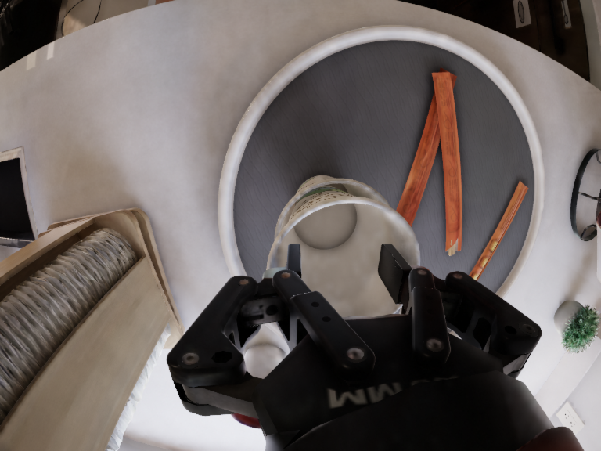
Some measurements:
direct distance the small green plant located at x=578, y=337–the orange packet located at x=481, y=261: 399 mm
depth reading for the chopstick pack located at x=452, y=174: 279 mm
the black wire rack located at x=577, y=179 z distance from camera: 306 mm
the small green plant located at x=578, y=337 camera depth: 336 mm
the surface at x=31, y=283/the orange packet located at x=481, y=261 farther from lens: The orange packet located at x=481, y=261
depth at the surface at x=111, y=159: 292 mm
